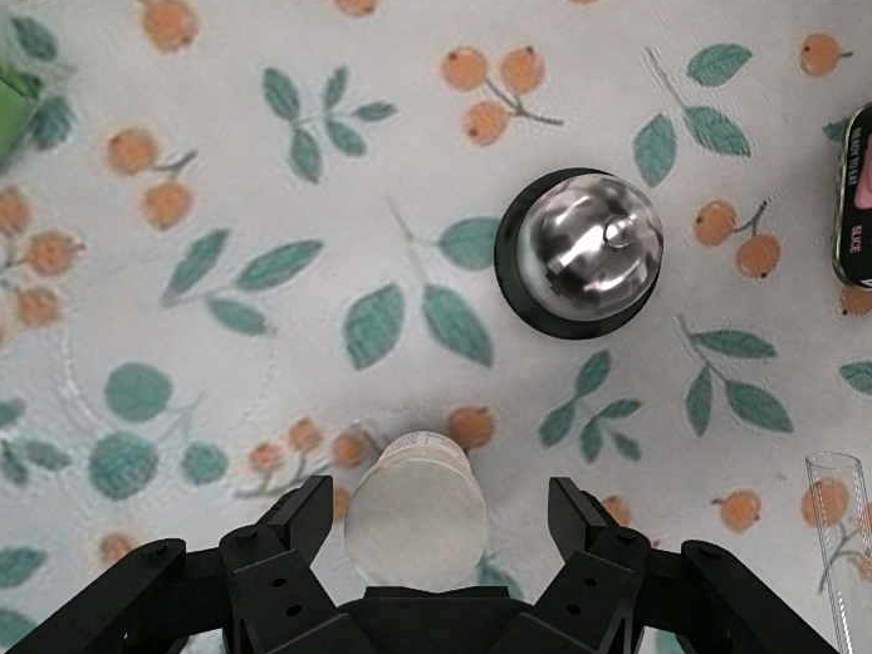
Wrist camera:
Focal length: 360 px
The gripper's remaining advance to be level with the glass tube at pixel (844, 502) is 2.7 centimetres.
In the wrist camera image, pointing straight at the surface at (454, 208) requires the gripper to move up.
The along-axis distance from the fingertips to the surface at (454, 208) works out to 4.5 centimetres.
